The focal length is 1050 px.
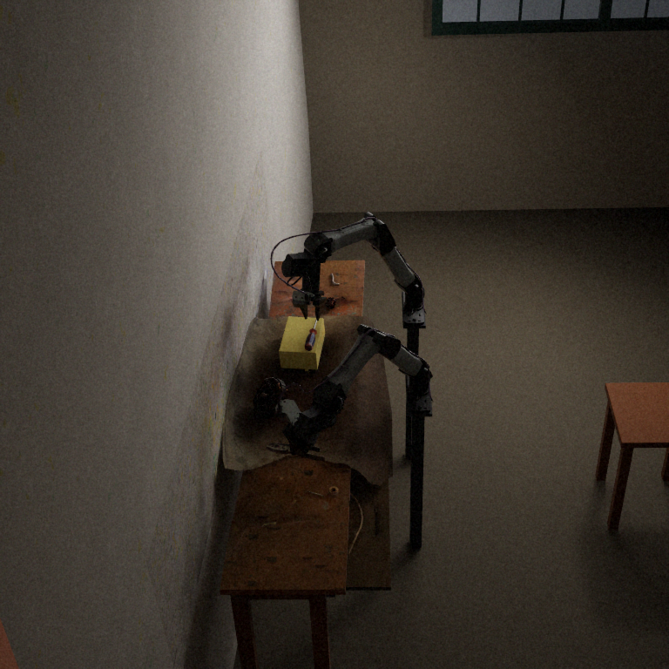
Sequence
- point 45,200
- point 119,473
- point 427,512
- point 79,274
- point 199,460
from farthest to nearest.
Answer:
point 427,512
point 199,460
point 119,473
point 79,274
point 45,200

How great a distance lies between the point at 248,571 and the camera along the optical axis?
2861 mm

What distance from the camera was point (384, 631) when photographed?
11.725ft

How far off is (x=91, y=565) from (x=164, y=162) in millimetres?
983

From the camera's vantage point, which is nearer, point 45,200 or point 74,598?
point 45,200

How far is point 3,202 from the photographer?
1533mm

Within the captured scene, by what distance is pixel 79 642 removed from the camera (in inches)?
75.58

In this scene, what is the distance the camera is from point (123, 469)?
2.18m

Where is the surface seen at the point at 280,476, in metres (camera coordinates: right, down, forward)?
(-0.163, 0.427, 3.140)

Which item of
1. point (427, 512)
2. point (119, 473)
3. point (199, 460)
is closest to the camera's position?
point (119, 473)

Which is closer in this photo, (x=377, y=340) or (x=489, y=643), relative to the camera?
(x=377, y=340)

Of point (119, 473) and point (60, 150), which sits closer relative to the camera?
point (60, 150)

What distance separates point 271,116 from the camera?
13.799ft

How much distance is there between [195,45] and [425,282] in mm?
2591

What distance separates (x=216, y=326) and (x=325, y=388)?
0.41 metres

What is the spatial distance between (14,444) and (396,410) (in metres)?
2.97

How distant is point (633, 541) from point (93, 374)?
2530mm

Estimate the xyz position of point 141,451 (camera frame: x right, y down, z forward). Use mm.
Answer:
(-429, 260, 2325)

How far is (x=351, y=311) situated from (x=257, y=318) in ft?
1.12

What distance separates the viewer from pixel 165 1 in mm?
2457

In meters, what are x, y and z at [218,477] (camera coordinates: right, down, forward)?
(-0.353, 0.434, 3.172)

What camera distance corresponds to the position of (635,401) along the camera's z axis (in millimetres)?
3761

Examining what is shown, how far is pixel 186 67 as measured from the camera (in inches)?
106.13
